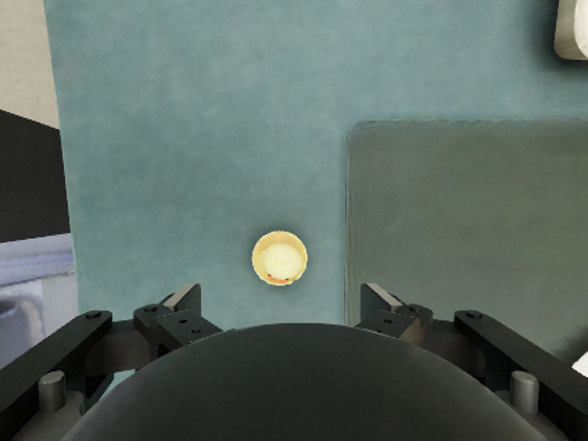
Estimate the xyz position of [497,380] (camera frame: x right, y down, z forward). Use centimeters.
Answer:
(5.6, 4.5, 8.6)

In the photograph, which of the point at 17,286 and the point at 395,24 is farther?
the point at 17,286

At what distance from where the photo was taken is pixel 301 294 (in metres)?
0.27

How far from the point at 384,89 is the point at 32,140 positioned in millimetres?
395

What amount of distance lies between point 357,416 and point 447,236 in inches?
11.23

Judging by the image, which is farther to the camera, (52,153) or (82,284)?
(52,153)

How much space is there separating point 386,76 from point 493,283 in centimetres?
20.9

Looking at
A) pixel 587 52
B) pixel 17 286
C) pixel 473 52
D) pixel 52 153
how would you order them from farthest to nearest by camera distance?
pixel 17 286 > pixel 52 153 > pixel 473 52 > pixel 587 52

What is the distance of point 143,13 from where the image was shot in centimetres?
24.7

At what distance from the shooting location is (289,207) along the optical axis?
0.27 metres

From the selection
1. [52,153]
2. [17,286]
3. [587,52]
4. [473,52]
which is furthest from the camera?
[17,286]

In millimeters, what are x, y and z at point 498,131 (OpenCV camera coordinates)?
(178, -79, 271)

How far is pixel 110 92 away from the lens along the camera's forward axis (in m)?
0.25

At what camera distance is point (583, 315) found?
0.29 meters

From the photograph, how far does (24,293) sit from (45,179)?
0.574 ft

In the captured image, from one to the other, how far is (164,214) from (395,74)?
0.789ft

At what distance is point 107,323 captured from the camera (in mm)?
98

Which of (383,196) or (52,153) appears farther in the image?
(52,153)

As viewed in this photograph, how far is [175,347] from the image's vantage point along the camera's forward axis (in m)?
0.07

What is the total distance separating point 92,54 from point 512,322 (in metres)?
0.45

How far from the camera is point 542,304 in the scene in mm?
283

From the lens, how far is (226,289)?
0.27 meters

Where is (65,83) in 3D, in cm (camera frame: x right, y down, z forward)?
(-20.2, -12.0, 24.6)
